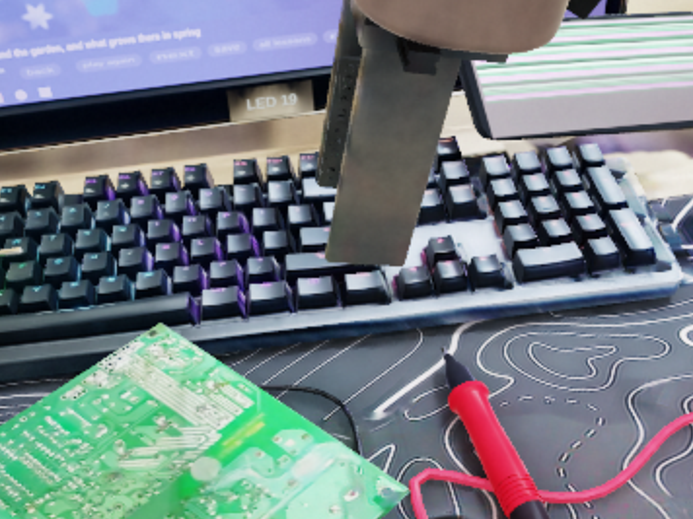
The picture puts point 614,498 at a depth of 396 millimetres.
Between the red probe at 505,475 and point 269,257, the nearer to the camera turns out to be the red probe at 505,475.
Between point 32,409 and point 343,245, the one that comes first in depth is point 343,245.
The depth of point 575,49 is 553 millimetres.
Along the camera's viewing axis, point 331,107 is 312 millimetres out.
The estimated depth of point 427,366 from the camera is 460 millimetres.
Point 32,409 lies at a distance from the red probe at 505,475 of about 198 millimetres.
